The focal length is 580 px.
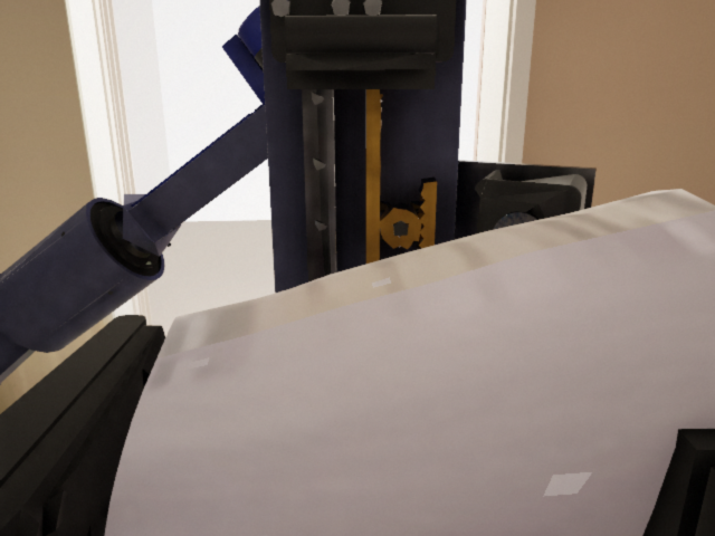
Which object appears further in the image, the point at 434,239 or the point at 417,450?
the point at 434,239

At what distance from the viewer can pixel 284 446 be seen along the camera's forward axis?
1.86 inches

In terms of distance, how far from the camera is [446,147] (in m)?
0.139

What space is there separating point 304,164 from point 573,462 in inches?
4.01

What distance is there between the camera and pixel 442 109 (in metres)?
0.137

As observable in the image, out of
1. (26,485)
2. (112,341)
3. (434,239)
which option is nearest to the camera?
(26,485)

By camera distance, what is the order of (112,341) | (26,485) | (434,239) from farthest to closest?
(434,239)
(112,341)
(26,485)

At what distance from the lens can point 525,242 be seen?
2.28 inches

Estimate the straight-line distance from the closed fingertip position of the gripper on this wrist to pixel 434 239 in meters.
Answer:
0.074

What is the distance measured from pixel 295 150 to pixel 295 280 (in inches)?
1.33

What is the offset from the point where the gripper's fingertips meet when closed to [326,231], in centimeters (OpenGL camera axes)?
(-1.0, 2.2, -7.1)

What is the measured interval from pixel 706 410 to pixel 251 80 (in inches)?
12.96

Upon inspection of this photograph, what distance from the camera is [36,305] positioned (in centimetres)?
35.9

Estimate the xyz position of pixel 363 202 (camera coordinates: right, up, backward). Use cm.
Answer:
(0.2, 1.6, -14.4)

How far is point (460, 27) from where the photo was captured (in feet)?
0.429

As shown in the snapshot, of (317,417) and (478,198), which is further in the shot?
(478,198)

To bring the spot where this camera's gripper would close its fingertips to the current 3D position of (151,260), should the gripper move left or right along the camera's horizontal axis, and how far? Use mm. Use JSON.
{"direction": "left", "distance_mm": 138}

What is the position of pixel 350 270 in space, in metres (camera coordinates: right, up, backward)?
(-0.001, 0.000, -0.064)

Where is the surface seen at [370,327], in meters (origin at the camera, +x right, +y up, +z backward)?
(0.001, -0.005, -0.052)

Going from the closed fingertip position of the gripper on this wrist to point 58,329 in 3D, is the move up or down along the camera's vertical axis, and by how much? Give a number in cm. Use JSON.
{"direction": "down", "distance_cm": 2.6}

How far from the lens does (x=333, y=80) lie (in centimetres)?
6.2

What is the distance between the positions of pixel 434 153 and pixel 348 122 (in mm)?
22

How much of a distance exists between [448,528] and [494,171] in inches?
4.36

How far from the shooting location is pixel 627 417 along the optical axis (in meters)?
0.047

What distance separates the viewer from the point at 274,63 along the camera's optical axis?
134 millimetres

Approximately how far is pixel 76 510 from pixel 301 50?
0.048 m

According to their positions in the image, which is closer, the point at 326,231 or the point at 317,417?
the point at 317,417
